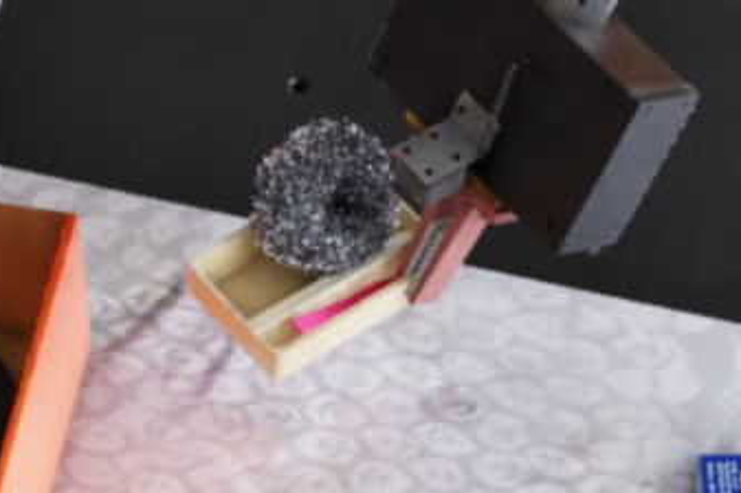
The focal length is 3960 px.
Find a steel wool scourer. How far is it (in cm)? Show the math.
Pixel: (293, 229)
Edge pixels: (303, 128), (340, 274)
Size in the image = √((340 − 303)² + (274 − 128)²) = 151 px
Actual size ≈ 7.1 cm
Depth = focal length × actual size / size in the image = 3960 × 7.1 / 151 = 186.2 cm
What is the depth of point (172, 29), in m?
2.269
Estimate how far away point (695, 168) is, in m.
2.206
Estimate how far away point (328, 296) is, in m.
1.856
